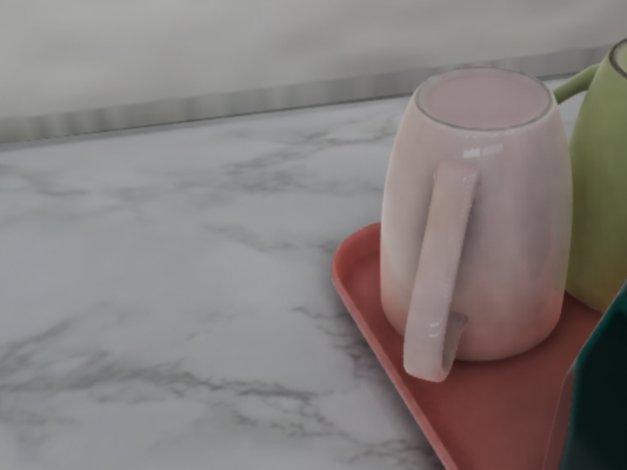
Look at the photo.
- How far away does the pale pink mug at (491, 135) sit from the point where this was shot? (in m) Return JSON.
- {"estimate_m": 0.278}
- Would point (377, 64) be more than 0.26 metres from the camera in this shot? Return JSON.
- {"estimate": true}
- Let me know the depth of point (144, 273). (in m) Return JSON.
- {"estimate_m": 0.397}
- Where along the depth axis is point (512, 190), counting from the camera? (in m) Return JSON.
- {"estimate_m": 0.285}
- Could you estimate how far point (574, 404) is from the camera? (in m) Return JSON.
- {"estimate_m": 0.215}
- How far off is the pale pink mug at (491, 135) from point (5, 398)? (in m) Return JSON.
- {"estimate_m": 0.229}
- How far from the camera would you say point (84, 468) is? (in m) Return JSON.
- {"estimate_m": 0.306}
